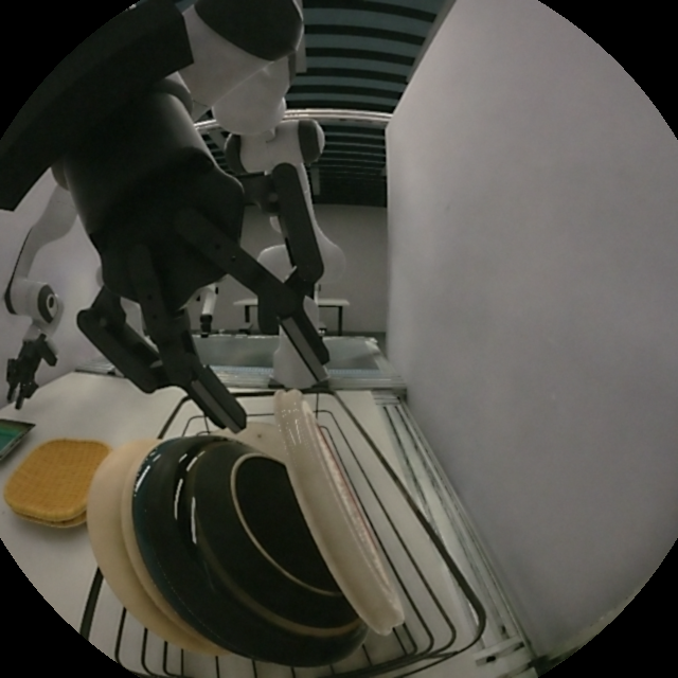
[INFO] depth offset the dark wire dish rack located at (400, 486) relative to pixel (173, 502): 10 cm
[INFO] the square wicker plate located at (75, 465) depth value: 26 cm
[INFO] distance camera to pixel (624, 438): 12 cm
